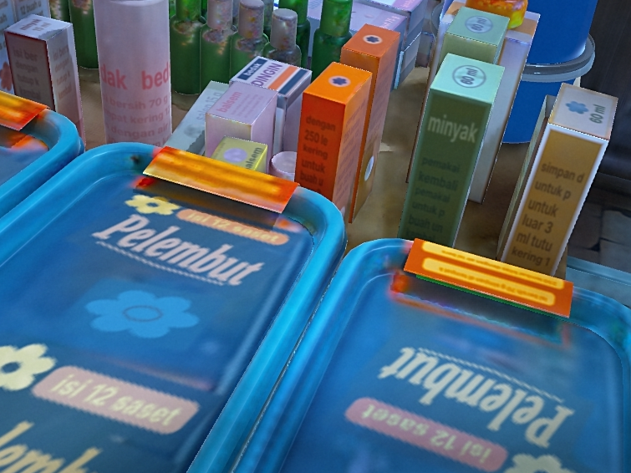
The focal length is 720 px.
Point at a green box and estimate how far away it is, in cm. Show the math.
Position in the image: (446, 134)
Opposite edges: (417, 142), (478, 160)
Size in pixels = sqrt((478 - 417)^2 + (160 - 142)^2) = 64 px
Physical size: about 2.8 cm
Depth = focal length * physical size / size in pixels = 720 * 2.8 / 64 = 31.5 cm
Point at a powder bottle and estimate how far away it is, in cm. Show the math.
Position in the image: (126, 48)
Opposite edges: (98, 66), (170, 64)
Size in pixels = sqrt((170 - 98)^2 + (66 - 64)^2) = 72 px
Physical size: about 3.8 cm
Depth = focal length * physical size / size in pixels = 720 * 3.8 / 72 = 38.0 cm
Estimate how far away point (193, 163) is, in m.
0.33
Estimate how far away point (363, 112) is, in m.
0.36
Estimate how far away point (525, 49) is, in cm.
39.5
